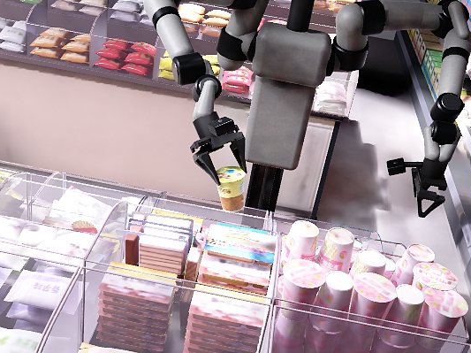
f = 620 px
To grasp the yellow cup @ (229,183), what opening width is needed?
56 mm
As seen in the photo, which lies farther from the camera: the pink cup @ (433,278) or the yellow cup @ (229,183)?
the yellow cup
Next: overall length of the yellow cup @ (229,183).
99 mm
